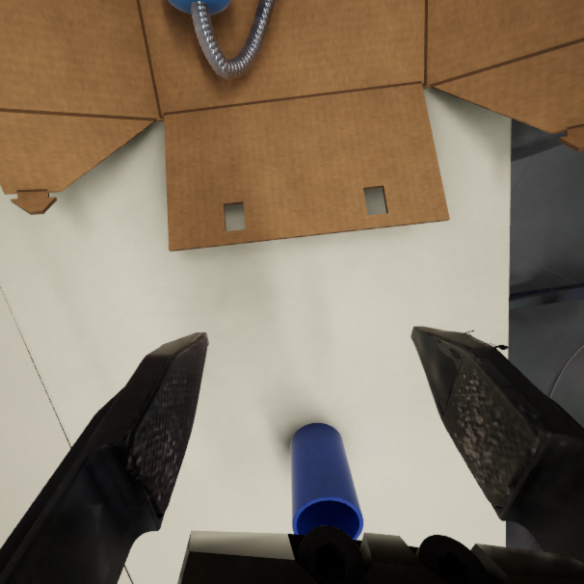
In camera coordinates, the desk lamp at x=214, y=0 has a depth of 15 cm.
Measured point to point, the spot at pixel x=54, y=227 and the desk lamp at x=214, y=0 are 19 cm apart.
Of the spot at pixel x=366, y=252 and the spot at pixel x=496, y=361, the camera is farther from the spot at pixel x=366, y=252.
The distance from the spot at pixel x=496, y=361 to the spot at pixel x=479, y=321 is 21 cm.
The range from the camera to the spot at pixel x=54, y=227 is 22 cm.
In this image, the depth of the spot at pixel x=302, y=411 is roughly 26 cm.
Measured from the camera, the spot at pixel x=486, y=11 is 18 cm away.
